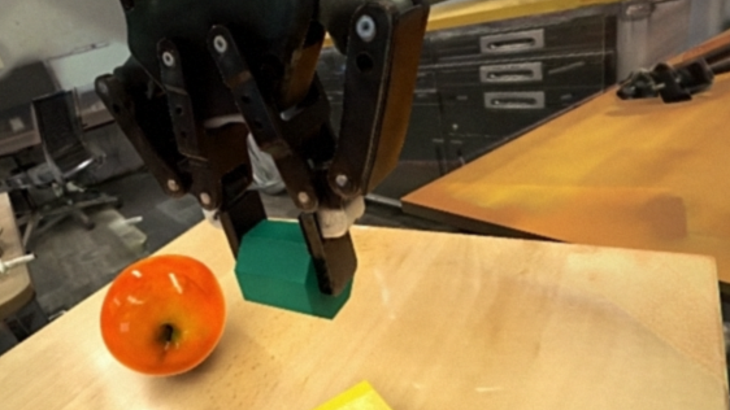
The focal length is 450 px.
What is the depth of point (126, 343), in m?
0.261
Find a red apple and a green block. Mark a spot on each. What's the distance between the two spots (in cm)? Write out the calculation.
Red apple: at (139, 322), depth ≈ 26.0 cm
Green block: at (277, 265), depth ≈ 17.9 cm
Offset in the image plane ≈ 9.3 cm
Depth offset = 26.0 - 17.9 = 8.1 cm
Distance = √(offset in the image plane² + depth offset²) = √(9.3² + 8.1²) = 12.3 cm
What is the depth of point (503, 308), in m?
0.276
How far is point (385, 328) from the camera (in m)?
0.287
